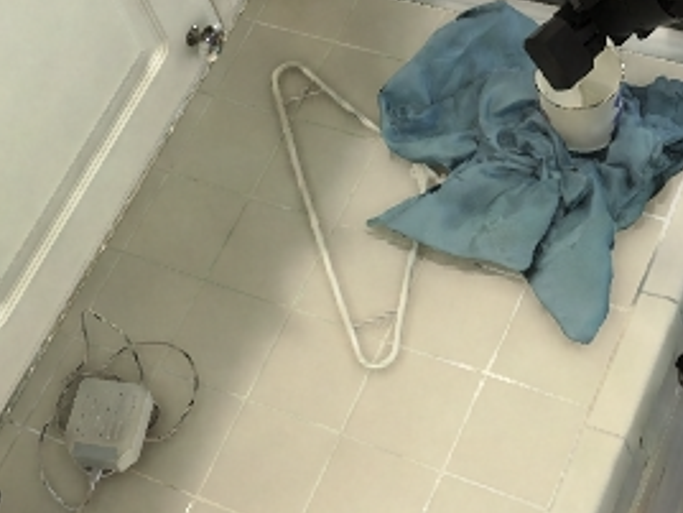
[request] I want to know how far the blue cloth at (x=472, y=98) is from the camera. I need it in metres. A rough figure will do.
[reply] approx. 1.6 m
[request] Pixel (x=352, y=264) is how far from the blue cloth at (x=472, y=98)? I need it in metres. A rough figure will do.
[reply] approx. 0.2 m
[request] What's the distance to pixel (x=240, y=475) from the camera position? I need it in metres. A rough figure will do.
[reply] approx. 1.5 m
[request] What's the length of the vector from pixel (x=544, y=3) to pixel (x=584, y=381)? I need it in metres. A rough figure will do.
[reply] approx. 0.5 m
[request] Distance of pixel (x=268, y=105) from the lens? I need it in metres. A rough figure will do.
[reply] approx. 1.7 m
